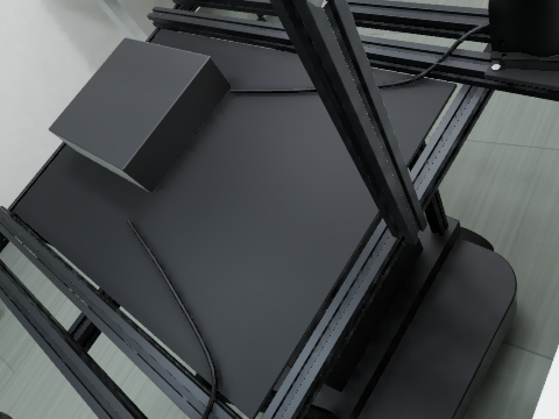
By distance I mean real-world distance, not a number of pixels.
The vector from the spot at x=394, y=327 to the spot at x=221, y=134 has a length of 23.4 in.
Straight-line distance, the spot at x=516, y=194 to the spot at x=415, y=397: 26.4 in.
The distance between the lens and the spot at x=394, y=327 is 40.1 in.
Along the optical axis, the spot at x=516, y=194 is offset behind the spot at x=330, y=418 by 14.4 in.
The distance from the camera to the spot at x=113, y=126 is 29.5 in.
